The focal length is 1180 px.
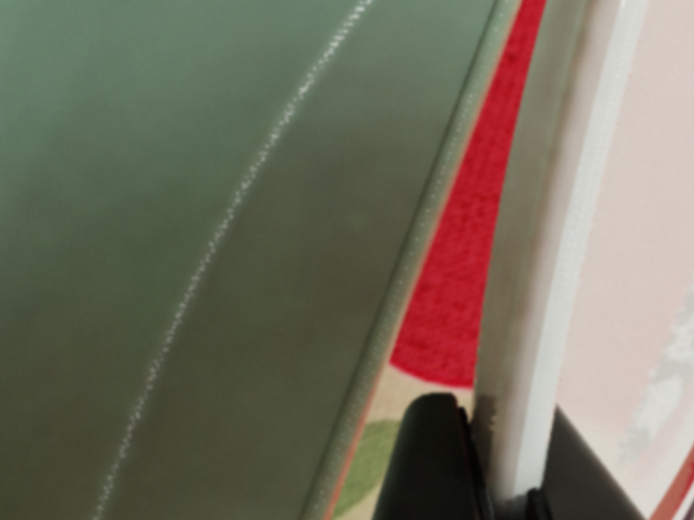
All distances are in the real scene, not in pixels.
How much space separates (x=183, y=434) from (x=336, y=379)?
38 millimetres

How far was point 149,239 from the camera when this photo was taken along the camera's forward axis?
0.294 meters

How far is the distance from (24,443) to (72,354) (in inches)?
0.92

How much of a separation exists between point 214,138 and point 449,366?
0.158m

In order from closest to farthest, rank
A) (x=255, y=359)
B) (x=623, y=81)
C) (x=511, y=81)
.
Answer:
(x=623, y=81), (x=255, y=359), (x=511, y=81)

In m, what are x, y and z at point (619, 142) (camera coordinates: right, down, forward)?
(0.028, -0.012, 0.119)

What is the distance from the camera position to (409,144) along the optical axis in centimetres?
29.4

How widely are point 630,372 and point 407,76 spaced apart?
0.161 m

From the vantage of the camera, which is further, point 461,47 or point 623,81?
point 461,47

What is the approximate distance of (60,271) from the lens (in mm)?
295

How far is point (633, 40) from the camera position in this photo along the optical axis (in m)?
0.066

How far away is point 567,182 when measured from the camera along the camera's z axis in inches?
2.67

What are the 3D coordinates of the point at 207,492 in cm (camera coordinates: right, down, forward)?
(-3.2, 5.3, 27.7)

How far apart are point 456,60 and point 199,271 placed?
0.084 m

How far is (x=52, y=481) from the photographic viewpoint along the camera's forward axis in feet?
0.919

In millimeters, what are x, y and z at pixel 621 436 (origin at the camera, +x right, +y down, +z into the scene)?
(36, 23, 157)

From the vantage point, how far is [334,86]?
0.301 metres

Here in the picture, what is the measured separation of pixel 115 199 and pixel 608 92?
0.799 feet

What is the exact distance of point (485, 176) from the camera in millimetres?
438

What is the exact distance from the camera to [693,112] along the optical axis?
0.465ft

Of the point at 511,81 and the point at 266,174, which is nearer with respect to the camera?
the point at 266,174

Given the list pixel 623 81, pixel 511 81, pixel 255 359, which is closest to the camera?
pixel 623 81
